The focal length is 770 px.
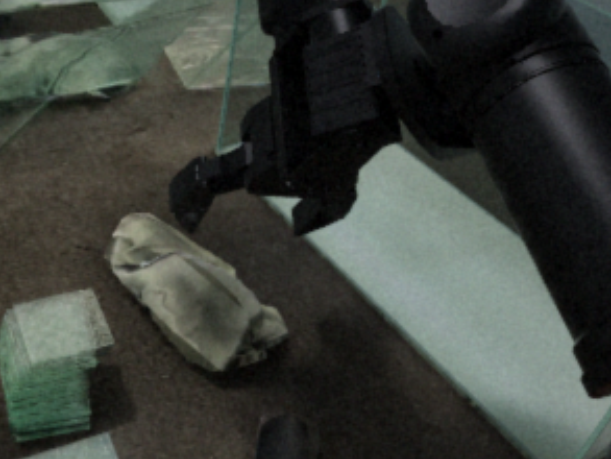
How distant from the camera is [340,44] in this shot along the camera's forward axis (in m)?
0.451

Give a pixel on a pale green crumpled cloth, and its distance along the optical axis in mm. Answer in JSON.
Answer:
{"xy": [94, 65], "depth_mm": 1094}

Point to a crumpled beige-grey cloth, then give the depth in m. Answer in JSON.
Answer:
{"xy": [182, 268], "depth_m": 0.748}

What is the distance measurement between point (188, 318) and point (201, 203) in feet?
0.490

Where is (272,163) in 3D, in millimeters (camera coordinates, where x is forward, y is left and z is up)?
(523, 23, 45)

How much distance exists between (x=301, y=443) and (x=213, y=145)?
1.627ft

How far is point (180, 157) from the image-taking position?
39.24 inches

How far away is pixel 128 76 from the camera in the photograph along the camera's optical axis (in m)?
1.107

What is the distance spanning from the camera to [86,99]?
1.063m

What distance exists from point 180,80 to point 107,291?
456 millimetres

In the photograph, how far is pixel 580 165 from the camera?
35.7cm

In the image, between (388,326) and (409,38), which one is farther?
(388,326)

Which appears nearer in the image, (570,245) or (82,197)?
(570,245)

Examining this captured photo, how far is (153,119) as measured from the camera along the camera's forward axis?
1053mm

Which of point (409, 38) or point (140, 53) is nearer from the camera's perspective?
point (409, 38)

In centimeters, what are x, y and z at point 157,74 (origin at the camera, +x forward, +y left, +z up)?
(115.1, 22.7, 23.8)

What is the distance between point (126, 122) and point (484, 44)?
2.438 feet

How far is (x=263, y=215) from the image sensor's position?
3.068 ft

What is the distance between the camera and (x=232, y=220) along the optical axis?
91.8cm
